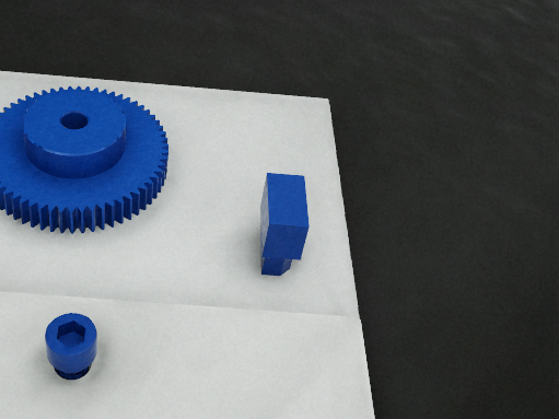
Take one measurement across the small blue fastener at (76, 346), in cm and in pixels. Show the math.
Real size ≈ 1.2 cm
Endpoints: (46, 346), (97, 346)
Size in pixels = 97 − 46 = 51 px
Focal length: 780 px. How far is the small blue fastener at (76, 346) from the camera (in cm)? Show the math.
Distance from the camera = focal length × real size ÷ size in pixels = 780 × 1.2 ÷ 51 = 18.4 cm
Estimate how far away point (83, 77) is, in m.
0.31
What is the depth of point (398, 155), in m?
0.29
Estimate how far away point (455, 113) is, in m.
0.31
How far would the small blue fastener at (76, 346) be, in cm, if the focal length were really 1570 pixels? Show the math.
Distance from the camera = focal length × real size ÷ size in pixels = 1570 × 1.2 ÷ 51 = 36.9 cm
